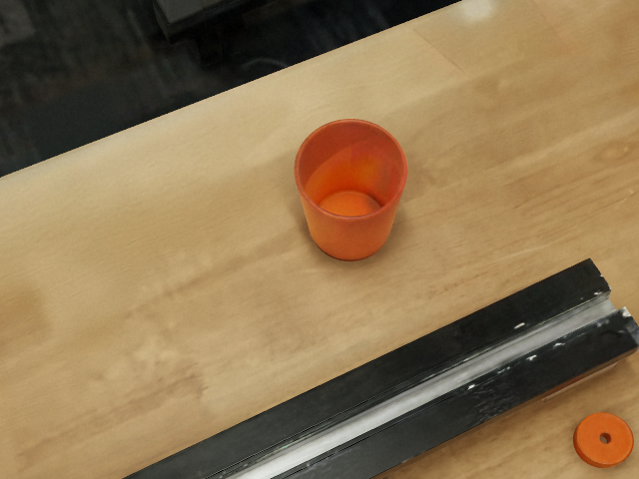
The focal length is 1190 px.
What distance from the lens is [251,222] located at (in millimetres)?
867

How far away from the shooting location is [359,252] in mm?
834

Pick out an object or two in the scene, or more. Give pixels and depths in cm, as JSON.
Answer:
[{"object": "long black slab", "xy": [378, 432], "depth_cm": 73.1}, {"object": "orange cup", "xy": [355, 209], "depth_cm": 86.9}]

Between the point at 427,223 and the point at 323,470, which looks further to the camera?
the point at 427,223

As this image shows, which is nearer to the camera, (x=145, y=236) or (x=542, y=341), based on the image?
(x=542, y=341)

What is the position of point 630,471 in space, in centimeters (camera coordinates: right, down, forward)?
(20.3, 15.2, 77.5)

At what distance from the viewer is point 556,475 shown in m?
0.775

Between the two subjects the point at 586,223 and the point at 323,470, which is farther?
the point at 586,223

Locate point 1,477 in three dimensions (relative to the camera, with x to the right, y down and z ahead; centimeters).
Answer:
(-21.0, 15.7, 78.3)

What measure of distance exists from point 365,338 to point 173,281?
0.144m

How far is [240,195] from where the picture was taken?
0.878m

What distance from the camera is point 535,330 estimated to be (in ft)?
2.509

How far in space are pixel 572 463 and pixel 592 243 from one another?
0.165m

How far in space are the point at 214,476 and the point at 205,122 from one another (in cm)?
30.1

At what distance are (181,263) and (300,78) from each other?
18.1 centimetres

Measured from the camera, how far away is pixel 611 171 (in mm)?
880

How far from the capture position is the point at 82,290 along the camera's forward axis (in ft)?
2.772

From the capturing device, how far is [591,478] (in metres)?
0.774
